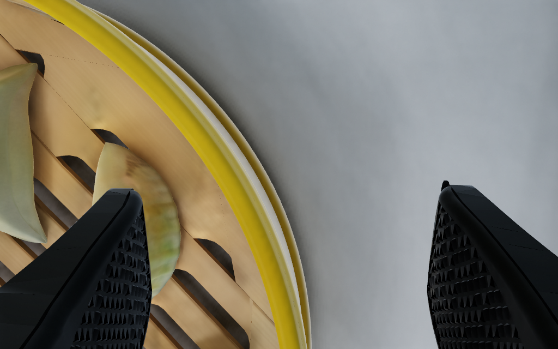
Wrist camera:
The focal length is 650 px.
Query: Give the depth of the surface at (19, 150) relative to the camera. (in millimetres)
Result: about 196 millimetres
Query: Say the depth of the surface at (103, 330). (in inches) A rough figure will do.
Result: about 4 inches
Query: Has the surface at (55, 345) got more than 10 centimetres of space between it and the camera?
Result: no
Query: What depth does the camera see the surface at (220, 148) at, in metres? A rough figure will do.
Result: about 0.16 metres
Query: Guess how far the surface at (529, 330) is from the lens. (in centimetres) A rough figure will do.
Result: about 8 centimetres
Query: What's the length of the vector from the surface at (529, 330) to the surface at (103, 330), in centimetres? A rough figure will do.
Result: about 6 centimetres
